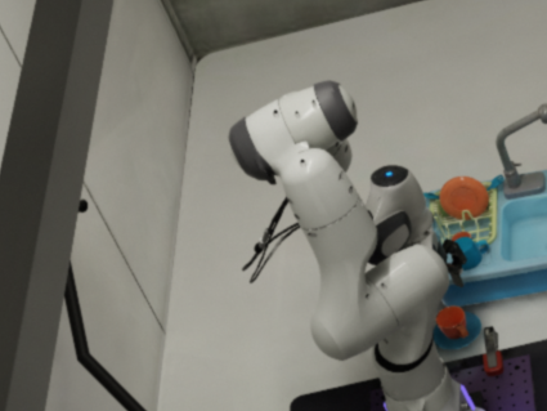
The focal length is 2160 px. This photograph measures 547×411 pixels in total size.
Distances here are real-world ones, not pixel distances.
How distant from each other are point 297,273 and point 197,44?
2.892 feet

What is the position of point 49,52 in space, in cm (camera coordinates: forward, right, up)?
(221.8, -23.0, 15.7)

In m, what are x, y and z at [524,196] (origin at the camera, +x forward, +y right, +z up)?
(4.271, 0.498, 0.018)

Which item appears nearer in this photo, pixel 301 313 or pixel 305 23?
pixel 301 313

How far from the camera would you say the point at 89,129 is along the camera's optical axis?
86.62 inches

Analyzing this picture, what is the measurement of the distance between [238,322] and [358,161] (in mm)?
487

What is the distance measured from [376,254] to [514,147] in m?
0.803

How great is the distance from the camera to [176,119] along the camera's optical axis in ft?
16.174

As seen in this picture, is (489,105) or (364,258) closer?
(364,258)

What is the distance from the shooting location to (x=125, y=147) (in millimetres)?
4526

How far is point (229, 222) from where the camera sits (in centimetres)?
469.6

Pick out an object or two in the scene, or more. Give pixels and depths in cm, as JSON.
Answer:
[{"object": "orange cup", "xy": [457, 320], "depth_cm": 421.4}, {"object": "yellow-green drying rack", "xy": [434, 205], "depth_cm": 433.6}, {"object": "grey faucet", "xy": [534, 182], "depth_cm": 427.0}]

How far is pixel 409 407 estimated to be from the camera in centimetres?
369.8

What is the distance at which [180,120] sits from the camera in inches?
195.16

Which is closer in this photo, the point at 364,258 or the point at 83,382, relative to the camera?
the point at 364,258

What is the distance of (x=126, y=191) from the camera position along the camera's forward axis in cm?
447.2

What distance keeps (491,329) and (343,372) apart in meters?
0.395

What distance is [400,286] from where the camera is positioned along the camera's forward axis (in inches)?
140.50
